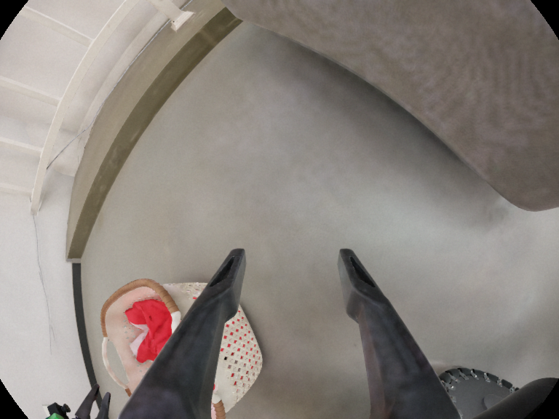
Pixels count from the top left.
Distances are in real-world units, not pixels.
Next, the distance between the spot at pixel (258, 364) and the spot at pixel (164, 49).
0.788 metres

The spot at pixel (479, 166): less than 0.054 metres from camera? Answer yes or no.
No

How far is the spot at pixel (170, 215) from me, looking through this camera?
0.448 metres

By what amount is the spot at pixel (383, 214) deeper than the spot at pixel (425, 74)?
0.166 metres

